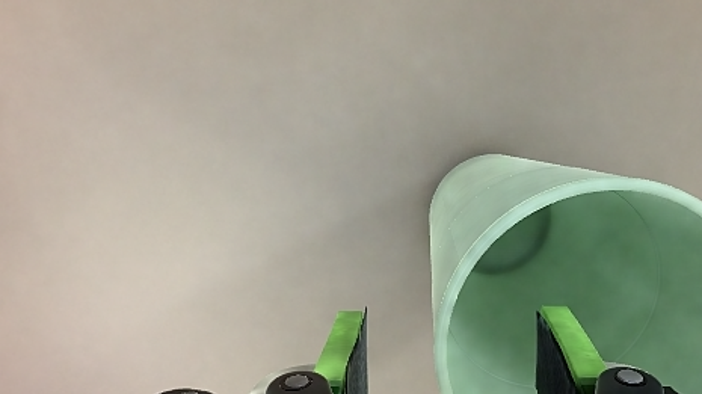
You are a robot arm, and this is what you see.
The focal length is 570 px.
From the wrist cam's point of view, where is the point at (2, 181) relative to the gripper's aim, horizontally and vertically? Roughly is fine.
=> Left by 21 cm; up by 2 cm.
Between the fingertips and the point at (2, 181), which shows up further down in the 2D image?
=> The fingertips.
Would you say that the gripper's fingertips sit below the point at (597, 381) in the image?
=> No.
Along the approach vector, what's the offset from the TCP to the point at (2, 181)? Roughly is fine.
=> ~13 cm.
